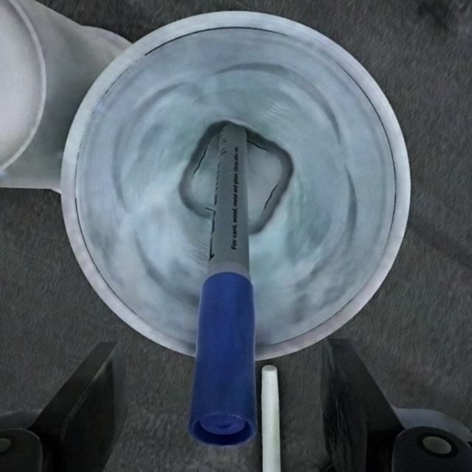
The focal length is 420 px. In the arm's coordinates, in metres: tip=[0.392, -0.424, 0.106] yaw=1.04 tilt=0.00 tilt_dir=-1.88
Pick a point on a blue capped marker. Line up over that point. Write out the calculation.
Blue capped marker: at (232, 167)
Where the gripper would land: (222, 358)
Offset right in the image ≈ 0.002 m
Offset up in the image ≈ 0.053 m
Image right, in the arm's axes = (cos(yaw), sin(yaw)) = (cos(1.04), sin(1.04)) = (0.506, 0.862)
Image up, in the arm's axes = (-sin(yaw), cos(yaw)) = (-0.862, 0.506)
Move = offset right × image right + offset up × image up = 0.002 × (0.506, 0.862) + 0.053 × (-0.862, 0.506) = (-0.045, 0.029) m
New position = tip + move = (0.392, -0.424) + (-0.045, 0.029) = (0.347, -0.395) m
Distance to move = √((-0.045)² + 0.029²) = 0.054 m
Lined up before the move (within 0.02 m)? 0.054 ≥ 0.02, so no
